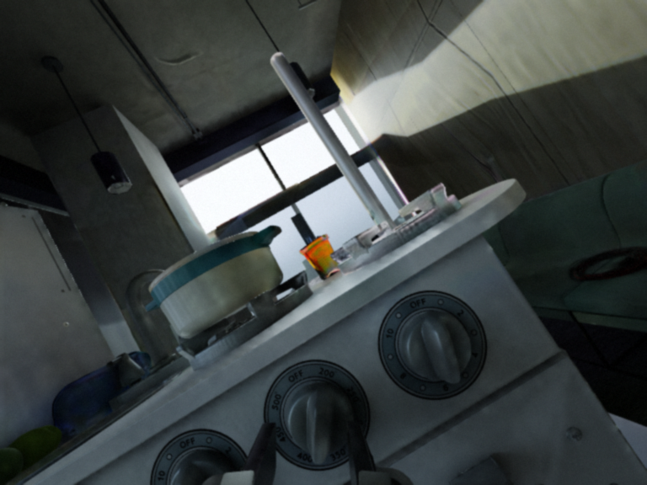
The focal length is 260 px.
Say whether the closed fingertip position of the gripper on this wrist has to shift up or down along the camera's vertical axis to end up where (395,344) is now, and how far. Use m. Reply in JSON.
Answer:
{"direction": "up", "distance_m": 0.039}

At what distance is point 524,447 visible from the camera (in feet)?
0.45

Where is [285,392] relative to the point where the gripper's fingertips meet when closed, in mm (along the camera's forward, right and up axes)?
(24, -16, 12)

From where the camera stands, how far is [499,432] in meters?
0.14

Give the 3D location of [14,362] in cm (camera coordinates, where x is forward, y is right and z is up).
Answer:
(32.8, -39.1, -15.2)

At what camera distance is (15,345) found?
33.8cm

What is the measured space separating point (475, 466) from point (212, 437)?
0.14m

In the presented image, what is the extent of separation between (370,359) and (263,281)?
131 millimetres

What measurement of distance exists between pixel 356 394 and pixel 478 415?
65mm

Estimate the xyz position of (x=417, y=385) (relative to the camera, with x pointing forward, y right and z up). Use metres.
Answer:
(0.143, 0.052, -0.079)

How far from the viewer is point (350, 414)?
0.451ft

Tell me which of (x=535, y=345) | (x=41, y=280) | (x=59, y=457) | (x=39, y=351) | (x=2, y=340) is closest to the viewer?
(x=535, y=345)

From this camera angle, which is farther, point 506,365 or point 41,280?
point 41,280

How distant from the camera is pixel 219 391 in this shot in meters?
0.14

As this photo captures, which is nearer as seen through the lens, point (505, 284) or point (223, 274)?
point (505, 284)

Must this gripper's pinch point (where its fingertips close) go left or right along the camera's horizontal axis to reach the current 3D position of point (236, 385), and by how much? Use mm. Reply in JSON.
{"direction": "left", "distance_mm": 44}

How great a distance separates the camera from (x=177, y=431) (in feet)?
0.48

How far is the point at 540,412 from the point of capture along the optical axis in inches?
5.41

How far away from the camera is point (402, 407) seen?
0.467 ft

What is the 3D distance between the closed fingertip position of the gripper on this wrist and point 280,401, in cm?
3.1

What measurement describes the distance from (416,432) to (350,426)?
0.165 feet

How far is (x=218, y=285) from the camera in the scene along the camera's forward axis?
222mm

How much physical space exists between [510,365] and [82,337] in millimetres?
571

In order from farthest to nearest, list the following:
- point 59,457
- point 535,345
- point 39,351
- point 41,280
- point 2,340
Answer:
point 41,280, point 39,351, point 2,340, point 59,457, point 535,345

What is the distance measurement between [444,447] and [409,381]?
1.47 inches

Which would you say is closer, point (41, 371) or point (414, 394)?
point (414, 394)

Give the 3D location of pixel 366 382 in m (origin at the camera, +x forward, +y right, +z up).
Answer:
(0.144, 0.024, -0.078)
